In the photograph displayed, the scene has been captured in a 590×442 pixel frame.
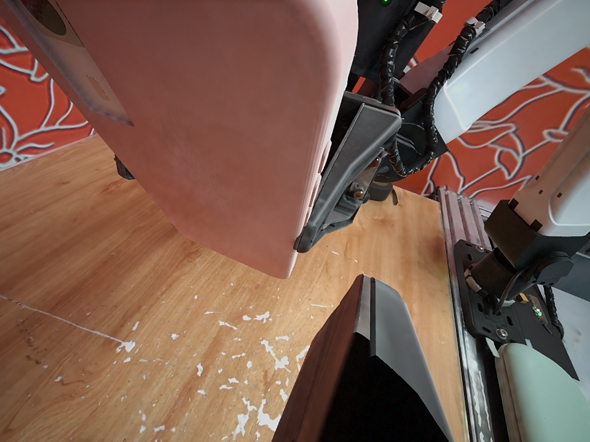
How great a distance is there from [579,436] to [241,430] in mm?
315

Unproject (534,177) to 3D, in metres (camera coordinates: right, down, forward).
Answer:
(0.275, -0.051, 0.338)

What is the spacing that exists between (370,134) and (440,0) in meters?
0.129

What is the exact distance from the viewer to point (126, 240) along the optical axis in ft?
1.138

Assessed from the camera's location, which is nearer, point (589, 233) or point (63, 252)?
point (63, 252)

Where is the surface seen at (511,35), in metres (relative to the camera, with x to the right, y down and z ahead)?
(0.148, -0.129, 0.200)

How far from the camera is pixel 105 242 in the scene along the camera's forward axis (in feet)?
1.100

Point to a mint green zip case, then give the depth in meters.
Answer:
(544, 398), 0.296 meters

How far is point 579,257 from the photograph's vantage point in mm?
609

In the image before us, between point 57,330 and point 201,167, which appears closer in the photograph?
point 201,167

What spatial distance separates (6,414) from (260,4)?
1.114ft

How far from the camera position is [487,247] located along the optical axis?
21.77 inches

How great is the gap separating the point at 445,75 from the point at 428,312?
309 mm

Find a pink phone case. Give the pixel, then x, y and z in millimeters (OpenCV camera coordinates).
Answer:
[239, 88], at (-10, -23, 45)

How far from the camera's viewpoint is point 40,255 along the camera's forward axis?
0.299 metres

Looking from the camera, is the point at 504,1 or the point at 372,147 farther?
the point at 504,1

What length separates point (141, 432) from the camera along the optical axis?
21.4 cm

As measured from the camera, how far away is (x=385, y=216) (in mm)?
545

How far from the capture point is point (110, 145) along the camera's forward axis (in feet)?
0.282
